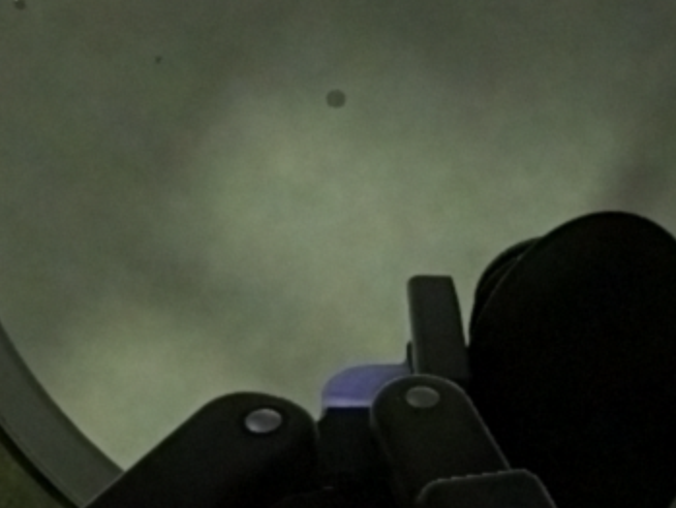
Checking: how far is point (285, 402) from my camera right now? Reply in plain English.
Answer: Somewhere near 0.120 meters.
Estimate how far from the lens point (649, 485) is. Reply in plain English.
Answer: 0.147 meters from the camera.
Point (419, 351) is how far from point (649, 485)? Reply in plain English.
Answer: They're about 0.039 meters apart.
How far is it from point (479, 322) over to point (589, 289)? Reply in plain English.
Answer: That's roughly 0.015 meters.
What is the distance between point (285, 402) and point (607, 318), measured point to point? Reply in plain English.
Answer: They're about 0.044 meters apart.
Range to point (632, 423)? Reply in plain English.
Answer: 0.142 meters, roughly.
